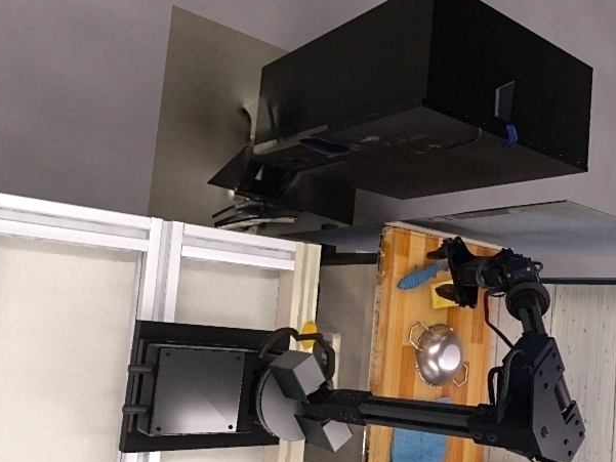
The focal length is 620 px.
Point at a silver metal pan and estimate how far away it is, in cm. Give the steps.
Pixel: (445, 365)
Endpoints: (430, 325), (446, 383)
Apparent size = sqrt((446 - 430)**2 + (383 - 325)**2) = 60 px
Actual size ~ 8.9 cm
Depth = focal length * actual size / apparent size = 620 * 8.9 / 60 = 92.0 cm
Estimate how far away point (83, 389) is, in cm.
68.2
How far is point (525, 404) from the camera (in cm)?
49.2
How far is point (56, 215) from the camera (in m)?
0.633
